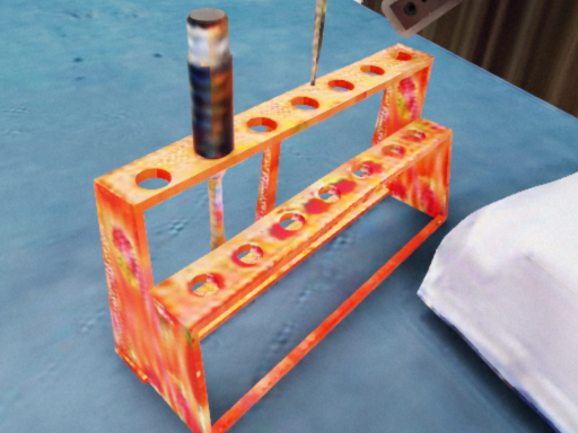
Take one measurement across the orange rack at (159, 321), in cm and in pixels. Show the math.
Real size ≈ 19.4 cm
Opposite edges: (115, 348), (422, 53)
Apparent size = √((422 - 115)² + (348 - 53)²) = 426 px
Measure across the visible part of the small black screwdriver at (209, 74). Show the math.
Real size ≈ 5.0 cm
Opposite edges: (206, 8), (214, 158)
Apparent size = √((214 - 206)² + (158 - 8)²) = 150 px
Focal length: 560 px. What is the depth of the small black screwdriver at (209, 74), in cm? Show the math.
Distance = focal length × real size / apparent size = 560 × 5.0 / 150 = 18.7 cm
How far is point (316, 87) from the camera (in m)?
0.243
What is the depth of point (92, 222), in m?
0.292
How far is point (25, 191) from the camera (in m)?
0.309
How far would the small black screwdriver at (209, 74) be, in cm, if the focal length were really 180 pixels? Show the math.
Distance = focal length × real size / apparent size = 180 × 5.0 / 150 = 6.0 cm
